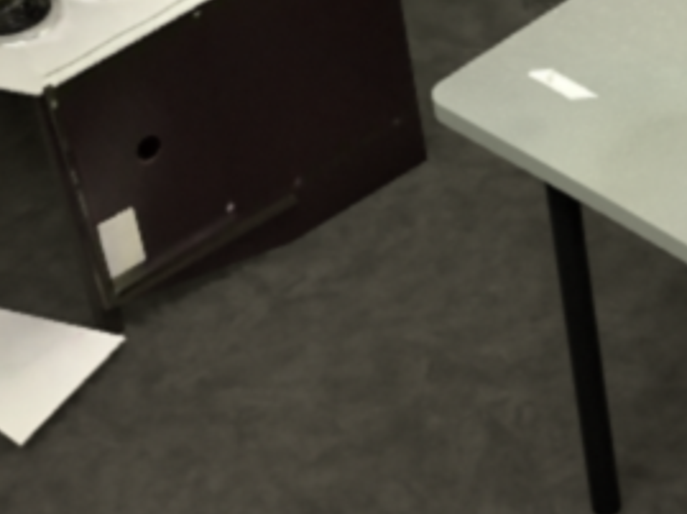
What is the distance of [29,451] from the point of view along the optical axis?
409.4cm

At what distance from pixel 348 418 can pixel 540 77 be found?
84.9cm

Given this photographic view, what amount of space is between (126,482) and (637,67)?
41.92 inches

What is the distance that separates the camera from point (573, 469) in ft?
12.794

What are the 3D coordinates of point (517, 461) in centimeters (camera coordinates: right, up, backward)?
(23.1, -27.2, -392.7)

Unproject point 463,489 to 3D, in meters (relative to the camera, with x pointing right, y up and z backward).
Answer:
(0.158, -0.306, -3.904)

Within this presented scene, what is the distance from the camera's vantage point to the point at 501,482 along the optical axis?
12.805 ft

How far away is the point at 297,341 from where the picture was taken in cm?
417.8

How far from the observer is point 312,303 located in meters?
4.235

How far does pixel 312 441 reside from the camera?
401.9 cm

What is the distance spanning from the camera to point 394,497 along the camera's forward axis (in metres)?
3.913

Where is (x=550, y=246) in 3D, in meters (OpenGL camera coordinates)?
(0.298, 0.014, -4.247)

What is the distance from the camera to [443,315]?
417.0 cm

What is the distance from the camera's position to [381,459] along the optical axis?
3972 millimetres

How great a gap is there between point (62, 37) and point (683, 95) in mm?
1068
